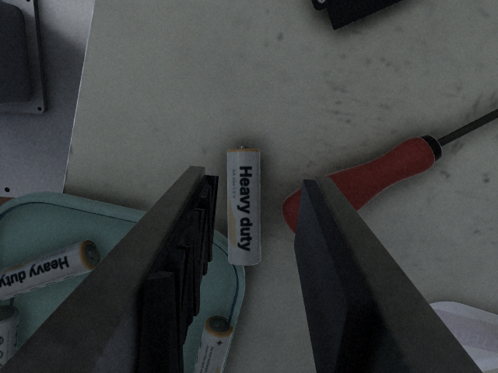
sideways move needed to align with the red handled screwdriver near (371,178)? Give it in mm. right: 47
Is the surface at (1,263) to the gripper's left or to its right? left
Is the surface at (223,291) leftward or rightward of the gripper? left
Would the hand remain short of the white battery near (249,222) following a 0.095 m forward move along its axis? no
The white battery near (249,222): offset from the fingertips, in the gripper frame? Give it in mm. left: 3, down: 26 and forward: 48
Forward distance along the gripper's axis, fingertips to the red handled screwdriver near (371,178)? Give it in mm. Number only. 56
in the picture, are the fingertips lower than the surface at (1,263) no
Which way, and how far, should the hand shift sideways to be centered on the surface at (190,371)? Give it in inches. left: 1.4
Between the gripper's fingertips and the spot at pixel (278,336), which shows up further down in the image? the spot at pixel (278,336)
